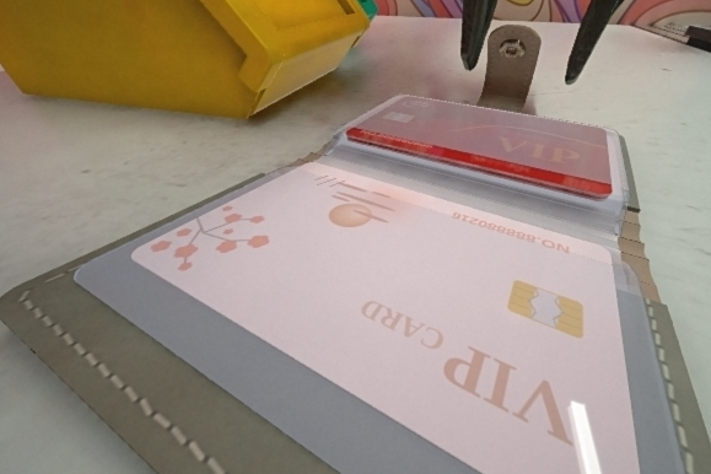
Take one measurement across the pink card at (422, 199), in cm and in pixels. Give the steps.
True span ≈ 8.5 cm
Endpoints: (304, 164), (611, 256)
Apparent span = √((611 − 304)² + (256 − 164)²) = 320 px
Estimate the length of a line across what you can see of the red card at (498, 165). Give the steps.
True span ≈ 8.4 cm
Endpoints: (345, 132), (612, 191)
Apparent span = √((612 − 345)² + (191 − 132)²) = 273 px
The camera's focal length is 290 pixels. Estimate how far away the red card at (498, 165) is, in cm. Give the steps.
Depth = focal length × true span / apparent span = 290 × 8.4 / 273 = 8.9 cm
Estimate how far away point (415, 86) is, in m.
0.186
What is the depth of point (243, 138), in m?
0.123
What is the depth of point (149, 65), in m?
0.130
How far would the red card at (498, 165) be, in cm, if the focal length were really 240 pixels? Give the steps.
Depth = focal length × true span / apparent span = 240 × 8.4 / 273 = 7.4 cm
